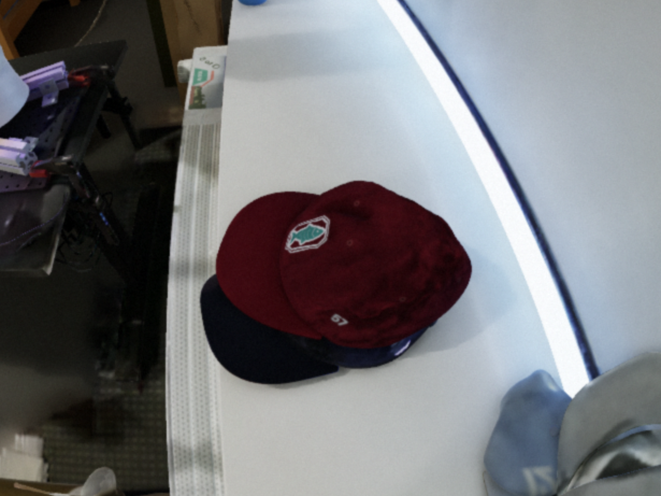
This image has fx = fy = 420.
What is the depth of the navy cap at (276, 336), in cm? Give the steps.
Real size ≈ 21.9 cm
Endpoints: (202, 321), (392, 361)
Size in pixels = sqrt((392 - 202)^2 + (361 - 321)^2) = 194 px
Distance from the camera = focal length * real size / size in pixels = 420 * 21.9 / 194 = 47.4 cm
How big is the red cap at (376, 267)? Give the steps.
Real size ≈ 28.1 cm
Endpoints: (225, 232), (465, 289)
Size in pixels = sqrt((465 - 225)^2 + (289 - 232)^2) = 247 px
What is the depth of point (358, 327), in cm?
42.6
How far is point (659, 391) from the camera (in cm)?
32.3
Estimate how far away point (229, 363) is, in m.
0.432
